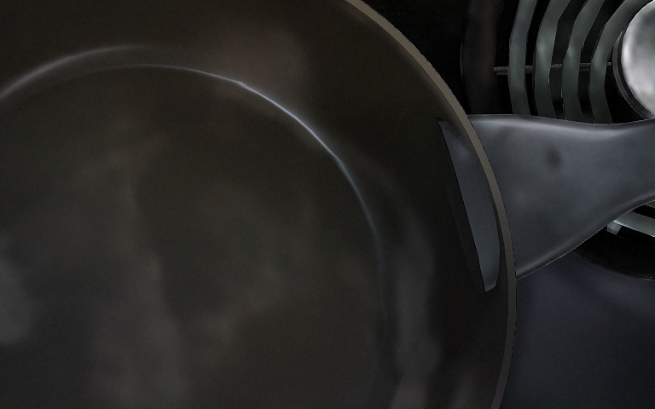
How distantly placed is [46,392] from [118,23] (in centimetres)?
14.6

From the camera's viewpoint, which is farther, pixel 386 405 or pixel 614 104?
pixel 614 104

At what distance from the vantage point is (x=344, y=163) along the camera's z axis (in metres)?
0.919

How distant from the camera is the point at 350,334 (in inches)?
35.87

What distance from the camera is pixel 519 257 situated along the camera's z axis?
86.6 cm

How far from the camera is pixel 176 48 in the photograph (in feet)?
2.988

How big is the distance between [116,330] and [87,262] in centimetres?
2.9

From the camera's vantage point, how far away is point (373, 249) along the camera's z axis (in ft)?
3.009

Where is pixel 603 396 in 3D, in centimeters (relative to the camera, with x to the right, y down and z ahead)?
(11.3, 7.8, 94.0)

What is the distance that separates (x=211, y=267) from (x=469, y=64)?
138 mm

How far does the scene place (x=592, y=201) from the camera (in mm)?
870

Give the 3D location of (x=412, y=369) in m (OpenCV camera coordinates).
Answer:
(0.033, 0.065, 0.903)

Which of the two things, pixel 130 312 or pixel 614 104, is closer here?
pixel 130 312

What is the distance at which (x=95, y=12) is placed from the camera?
88.8 centimetres

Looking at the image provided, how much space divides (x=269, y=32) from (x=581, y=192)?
0.137m

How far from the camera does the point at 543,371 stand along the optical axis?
937 mm

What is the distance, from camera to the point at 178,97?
2.996ft

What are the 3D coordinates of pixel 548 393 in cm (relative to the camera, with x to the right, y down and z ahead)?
(9.0, 7.7, 93.6)

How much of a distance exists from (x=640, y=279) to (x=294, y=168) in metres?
0.152

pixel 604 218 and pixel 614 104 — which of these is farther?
pixel 614 104

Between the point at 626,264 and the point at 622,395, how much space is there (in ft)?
0.176
